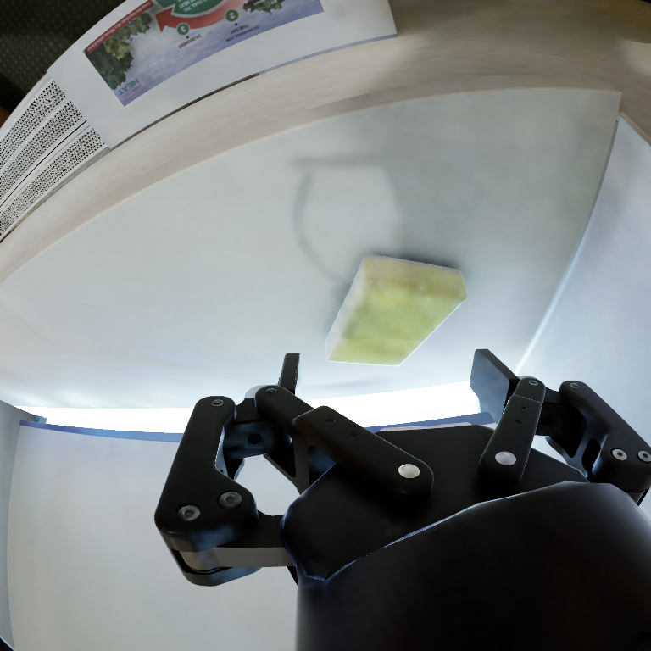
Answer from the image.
Find out if the point at (126, 118) is farther than 19 centimetres from the camera
Yes or no?
yes

Find out if the point at (397, 434) is farther than 4 centimetres from the camera
Yes or no?
yes

Find out if the point at (497, 34) is farther than 40 centimetres from the camera
Yes or no?
no

Find out if the point at (310, 100) is farther than 11 centimetres from the camera
Yes or no?
yes

